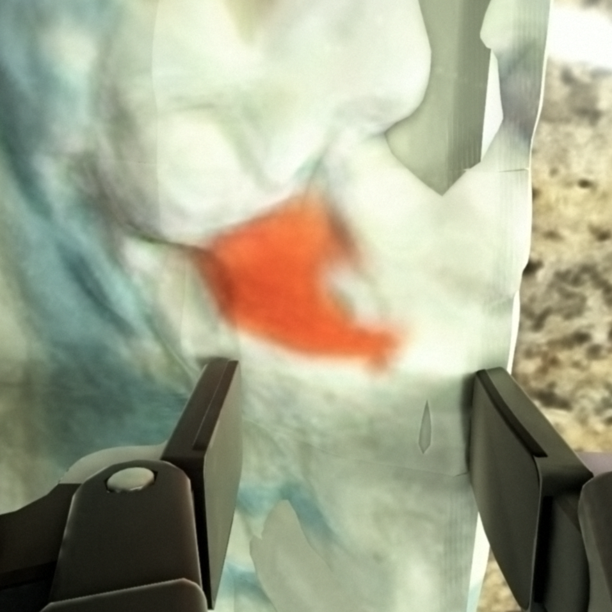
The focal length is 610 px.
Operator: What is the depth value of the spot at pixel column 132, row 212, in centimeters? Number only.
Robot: 10.5
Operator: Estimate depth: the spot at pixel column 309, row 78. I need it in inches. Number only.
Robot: 3.7
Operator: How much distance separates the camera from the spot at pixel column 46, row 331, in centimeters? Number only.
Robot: 13.6
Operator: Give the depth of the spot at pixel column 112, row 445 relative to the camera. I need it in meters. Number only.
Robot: 0.142
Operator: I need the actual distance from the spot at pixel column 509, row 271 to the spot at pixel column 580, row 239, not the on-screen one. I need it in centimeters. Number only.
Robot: 5.6
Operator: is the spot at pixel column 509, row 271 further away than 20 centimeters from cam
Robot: Nope.
